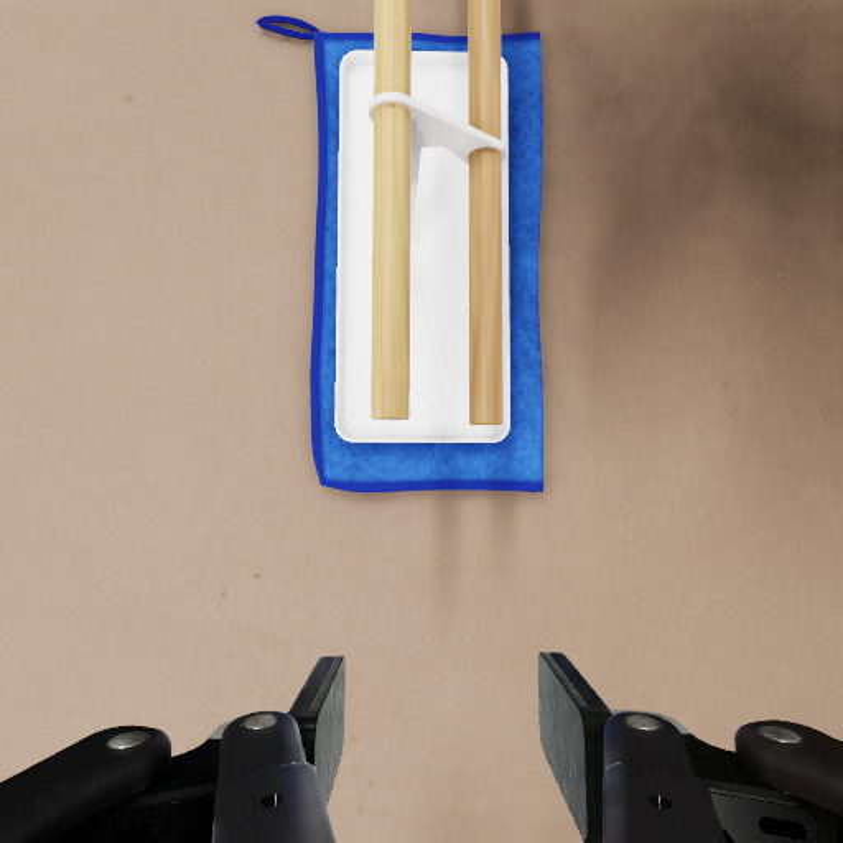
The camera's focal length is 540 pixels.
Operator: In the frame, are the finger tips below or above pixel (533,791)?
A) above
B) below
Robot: A)
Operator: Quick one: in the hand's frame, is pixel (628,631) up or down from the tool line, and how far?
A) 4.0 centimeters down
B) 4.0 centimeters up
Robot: A)
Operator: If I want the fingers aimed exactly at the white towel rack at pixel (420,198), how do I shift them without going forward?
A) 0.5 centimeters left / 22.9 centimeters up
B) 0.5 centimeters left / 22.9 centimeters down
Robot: A)
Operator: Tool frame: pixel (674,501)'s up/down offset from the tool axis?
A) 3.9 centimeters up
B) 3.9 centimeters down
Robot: A)
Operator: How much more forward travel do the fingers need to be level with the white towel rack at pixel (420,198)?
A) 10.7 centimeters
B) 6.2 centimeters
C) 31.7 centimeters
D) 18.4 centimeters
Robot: D)
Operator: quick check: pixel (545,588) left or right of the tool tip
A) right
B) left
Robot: A)
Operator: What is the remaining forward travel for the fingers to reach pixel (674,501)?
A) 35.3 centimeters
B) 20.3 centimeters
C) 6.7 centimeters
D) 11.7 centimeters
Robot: B)
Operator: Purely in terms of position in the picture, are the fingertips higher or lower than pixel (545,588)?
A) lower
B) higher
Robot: A)
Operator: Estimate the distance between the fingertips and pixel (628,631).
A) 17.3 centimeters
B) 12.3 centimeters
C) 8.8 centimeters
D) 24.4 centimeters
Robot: D)
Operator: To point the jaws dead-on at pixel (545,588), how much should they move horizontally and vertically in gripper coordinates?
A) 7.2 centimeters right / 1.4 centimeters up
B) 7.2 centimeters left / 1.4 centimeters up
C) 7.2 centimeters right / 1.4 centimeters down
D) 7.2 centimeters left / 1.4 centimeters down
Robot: C)
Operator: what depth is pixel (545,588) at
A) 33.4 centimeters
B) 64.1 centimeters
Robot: A)
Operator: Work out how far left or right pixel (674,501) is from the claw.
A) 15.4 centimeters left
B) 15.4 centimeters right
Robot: B)
